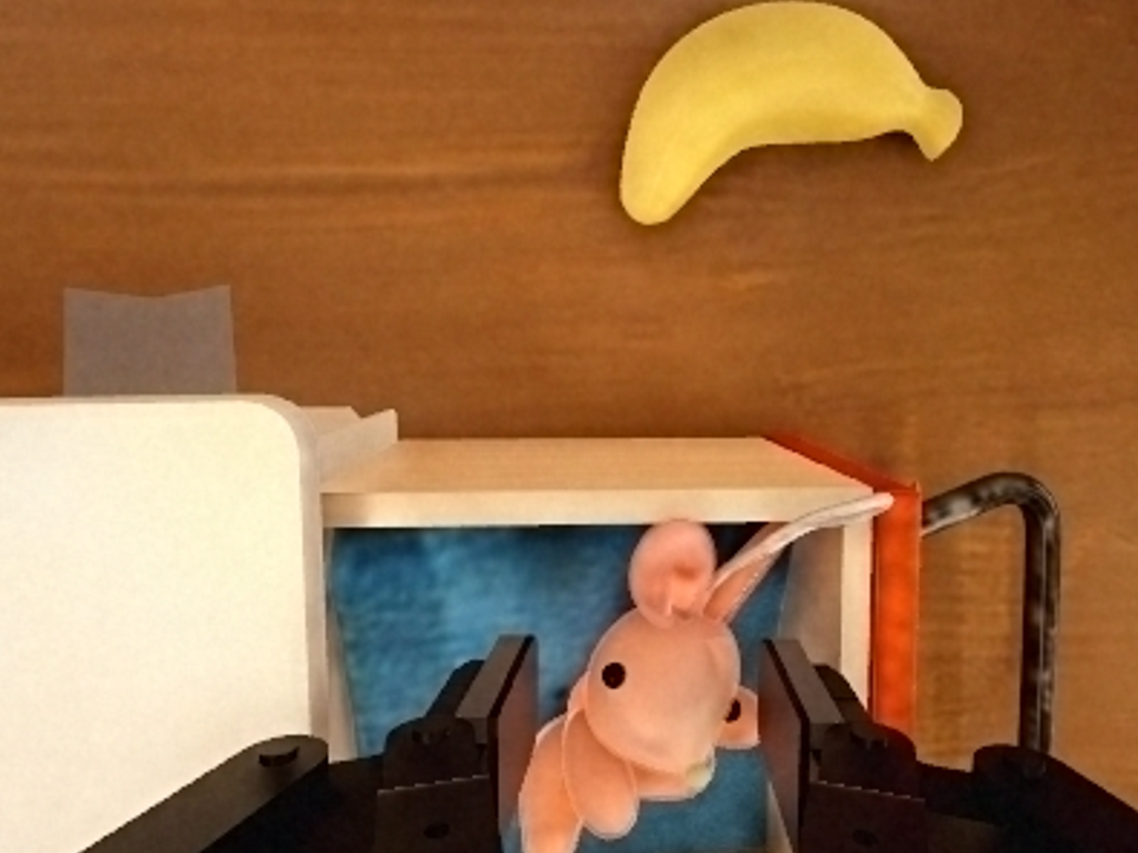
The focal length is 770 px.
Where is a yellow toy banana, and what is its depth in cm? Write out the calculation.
Position in the image: (675, 128)
Edges: (628, 131), (912, 66)
Apparent size = sqrt((912 - 628)^2 + (131 - 66)^2) = 291 px
Real size ≈ 7.7 cm
Depth = focal length * real size / apparent size = 770 * 7.7 / 291 = 20.4 cm
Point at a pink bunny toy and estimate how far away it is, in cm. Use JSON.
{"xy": [649, 739], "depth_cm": 14.2}
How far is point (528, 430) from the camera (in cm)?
22.5
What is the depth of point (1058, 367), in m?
0.238
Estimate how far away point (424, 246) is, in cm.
21.8
